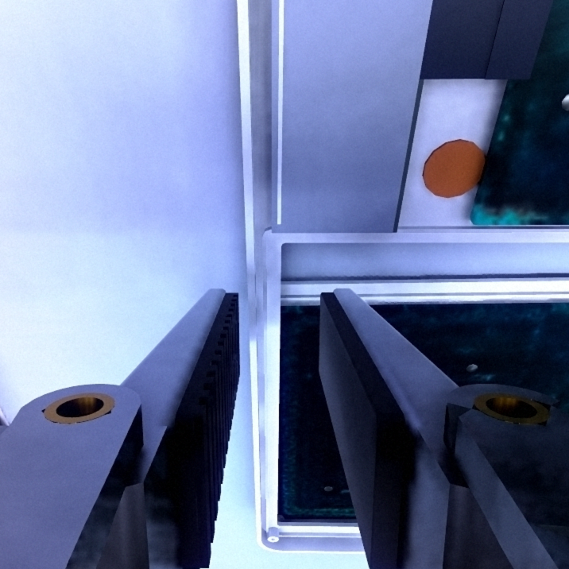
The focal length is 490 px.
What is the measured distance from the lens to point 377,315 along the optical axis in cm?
9.1

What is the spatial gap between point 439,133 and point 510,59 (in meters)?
0.02

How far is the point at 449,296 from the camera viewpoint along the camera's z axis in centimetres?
13.8

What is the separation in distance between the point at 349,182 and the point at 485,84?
3.1 cm

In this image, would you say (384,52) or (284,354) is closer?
(384,52)

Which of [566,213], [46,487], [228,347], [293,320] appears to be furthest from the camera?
[293,320]

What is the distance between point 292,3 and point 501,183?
0.06 m

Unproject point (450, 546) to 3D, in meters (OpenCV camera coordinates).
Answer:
(0.014, 0.022, 0.041)

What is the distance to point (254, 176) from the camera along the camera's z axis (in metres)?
0.11

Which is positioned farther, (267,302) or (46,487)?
(267,302)

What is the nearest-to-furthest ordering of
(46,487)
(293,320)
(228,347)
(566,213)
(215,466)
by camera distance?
(46,487)
(215,466)
(228,347)
(566,213)
(293,320)

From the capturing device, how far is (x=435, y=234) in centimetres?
11.7

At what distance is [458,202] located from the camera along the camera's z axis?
4.42 inches

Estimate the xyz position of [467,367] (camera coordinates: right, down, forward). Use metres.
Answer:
(0.056, 0.026, 0.152)

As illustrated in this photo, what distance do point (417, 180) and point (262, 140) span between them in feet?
0.12

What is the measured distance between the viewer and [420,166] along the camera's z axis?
10.7cm

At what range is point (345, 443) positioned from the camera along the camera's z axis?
76 mm

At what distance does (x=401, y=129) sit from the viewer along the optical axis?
100mm

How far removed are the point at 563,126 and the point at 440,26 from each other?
1.30 inches

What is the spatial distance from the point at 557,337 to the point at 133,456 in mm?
140

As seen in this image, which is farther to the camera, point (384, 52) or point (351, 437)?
point (384, 52)

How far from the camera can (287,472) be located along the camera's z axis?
18.3cm

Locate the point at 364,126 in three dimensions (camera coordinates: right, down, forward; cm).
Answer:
(1.6, -3.2, 9.9)
